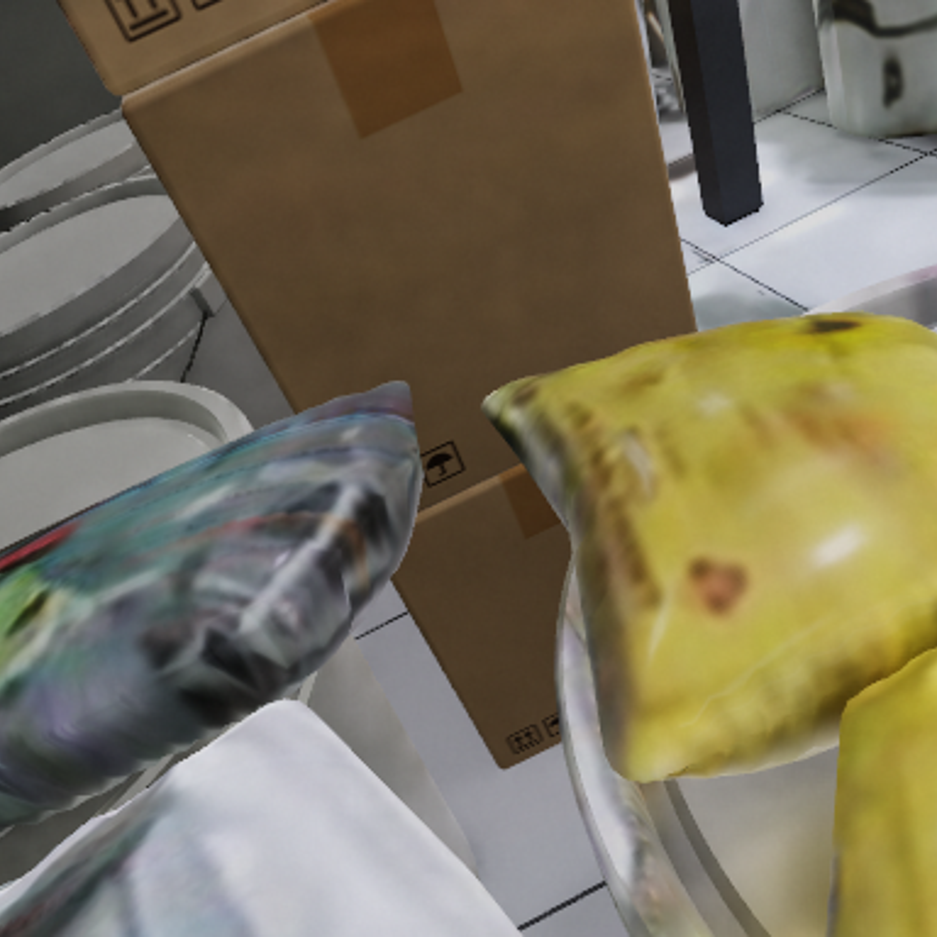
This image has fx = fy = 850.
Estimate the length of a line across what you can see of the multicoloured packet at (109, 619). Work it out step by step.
True size ≈ 8.4 cm
Edges: (60, 519), (175, 753)
Size in pixels = √((175 - 60)² + (753 - 519)²) = 261 px
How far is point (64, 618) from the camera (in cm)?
23.8
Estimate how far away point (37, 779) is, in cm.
23.9
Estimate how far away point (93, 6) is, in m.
0.308
